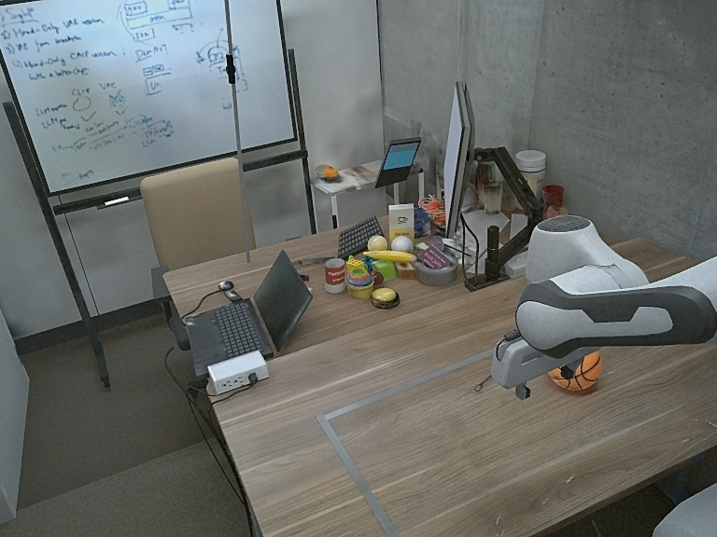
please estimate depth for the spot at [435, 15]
Approx. 2.82 metres.
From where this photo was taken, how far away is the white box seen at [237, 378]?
Approx. 1.51 metres.
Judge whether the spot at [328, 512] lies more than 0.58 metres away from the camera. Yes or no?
Yes.
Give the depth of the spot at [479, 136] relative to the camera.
Approx. 2.75 metres.
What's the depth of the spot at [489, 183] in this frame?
Approx. 2.39 metres.
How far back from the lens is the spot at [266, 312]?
Approx. 1.85 metres.
